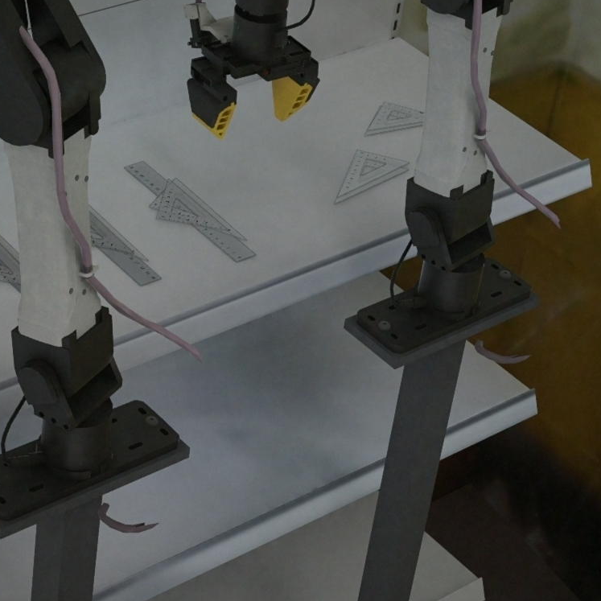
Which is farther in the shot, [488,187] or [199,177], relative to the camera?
[199,177]

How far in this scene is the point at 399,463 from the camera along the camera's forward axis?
224.2 cm

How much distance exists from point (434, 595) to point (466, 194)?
3.085ft

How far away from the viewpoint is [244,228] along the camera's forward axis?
223.6cm

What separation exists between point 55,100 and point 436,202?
54.3 cm

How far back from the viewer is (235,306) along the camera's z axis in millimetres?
2129

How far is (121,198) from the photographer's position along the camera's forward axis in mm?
2253

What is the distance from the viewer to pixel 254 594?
2773 millimetres

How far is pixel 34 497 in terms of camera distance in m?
1.802

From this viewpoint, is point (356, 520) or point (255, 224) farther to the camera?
point (356, 520)

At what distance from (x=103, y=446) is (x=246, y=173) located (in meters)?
0.583

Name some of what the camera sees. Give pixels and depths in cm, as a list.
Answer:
- stacked small set square [417, 117]: 247.0 cm
- clear ruler [129, 266]: 214.7 cm
- stacked long set square [356, 166]: 236.0 cm
- stacked ruler [227, 247]: 219.9 cm

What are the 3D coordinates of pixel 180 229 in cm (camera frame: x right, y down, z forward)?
(-13.1, -7.8, 221.9)

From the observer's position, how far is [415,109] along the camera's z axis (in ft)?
8.179

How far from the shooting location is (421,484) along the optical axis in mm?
2255

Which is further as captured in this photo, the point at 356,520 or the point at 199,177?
the point at 356,520

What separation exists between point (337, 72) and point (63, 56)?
0.929 meters

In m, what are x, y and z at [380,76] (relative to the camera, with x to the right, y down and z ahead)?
(0.100, -0.282, 2.547)
